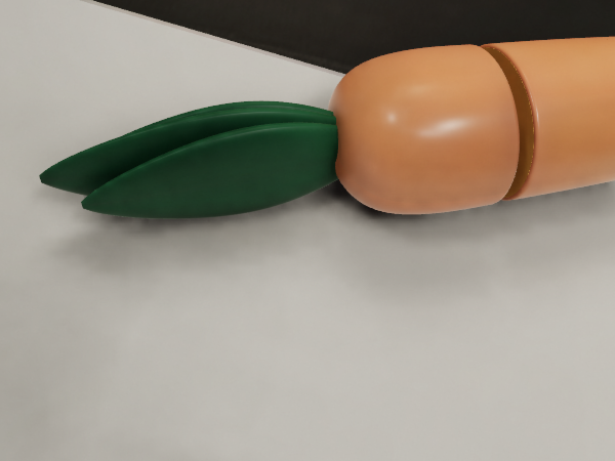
camera-to-point (460, 301) distance (mm) = 160
estimated depth of point (589, 313) (mm) = 162
the orange toy carrot near (409, 105) to point (120, 291) straight line (mm) = 73
distance camera to the orange toy carrot near (409, 105) (mm) = 141
